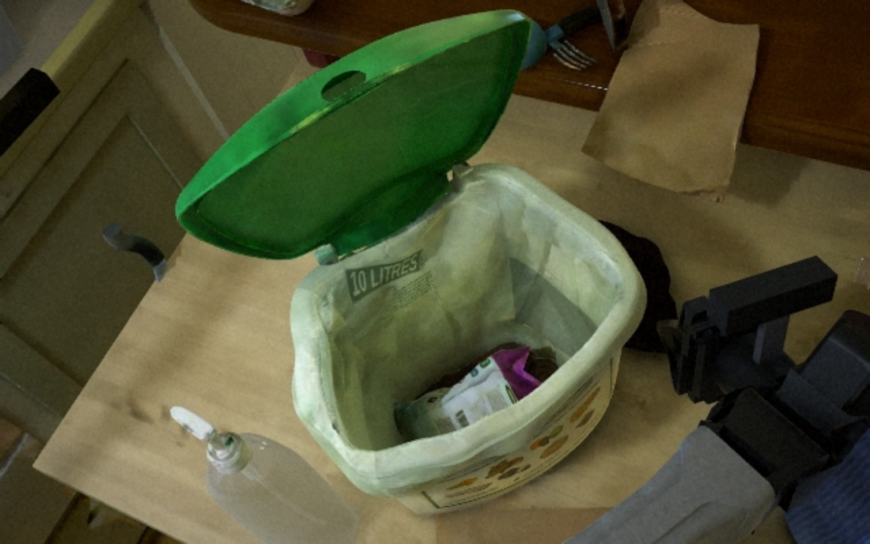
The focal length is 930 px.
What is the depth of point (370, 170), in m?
0.74
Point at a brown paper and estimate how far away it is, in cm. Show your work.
Position in the image: (657, 129)
Edges: (613, 75), (744, 116)
Size in pixels = √((744 - 613)² + (116 - 75)²) = 137 px
Real size ≈ 12.9 cm
Depth = focal length × real size / size in pixels = 930 × 12.9 / 137 = 87.6 cm
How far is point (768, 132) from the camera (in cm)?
84.9
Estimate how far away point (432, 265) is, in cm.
80.5
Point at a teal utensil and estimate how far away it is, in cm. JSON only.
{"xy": [556, 31], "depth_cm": 93.4}
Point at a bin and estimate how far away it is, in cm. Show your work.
Position in the image: (373, 135)
Edges: (206, 241), (525, 55)
Size in pixels = √((525 - 206)² + (241 - 55)²) = 369 px
Real size ≈ 27.5 cm
Depth = focal length × real size / size in pixels = 930 × 27.5 / 369 = 69.3 cm
